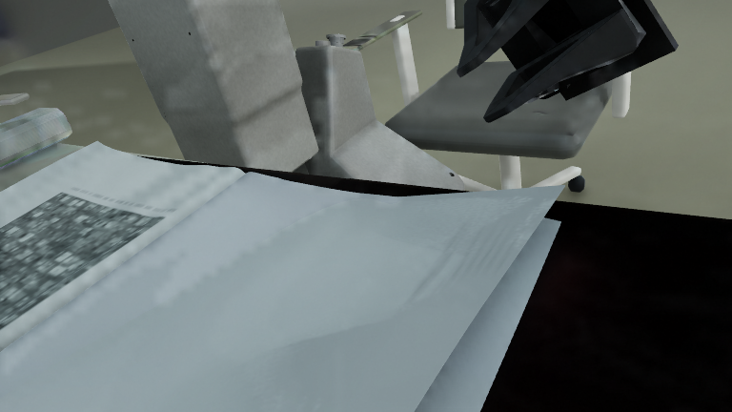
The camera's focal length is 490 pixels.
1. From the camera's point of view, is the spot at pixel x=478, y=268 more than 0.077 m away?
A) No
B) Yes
B
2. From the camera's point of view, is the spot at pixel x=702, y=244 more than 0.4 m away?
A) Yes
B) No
B
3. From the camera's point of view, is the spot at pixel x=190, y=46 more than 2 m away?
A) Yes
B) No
B
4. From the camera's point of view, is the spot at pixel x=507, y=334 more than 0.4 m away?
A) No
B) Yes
A
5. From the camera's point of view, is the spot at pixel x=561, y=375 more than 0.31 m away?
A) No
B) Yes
A
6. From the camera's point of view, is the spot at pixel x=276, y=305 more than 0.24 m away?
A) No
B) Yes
A
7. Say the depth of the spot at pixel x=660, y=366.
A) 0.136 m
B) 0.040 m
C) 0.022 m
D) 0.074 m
A
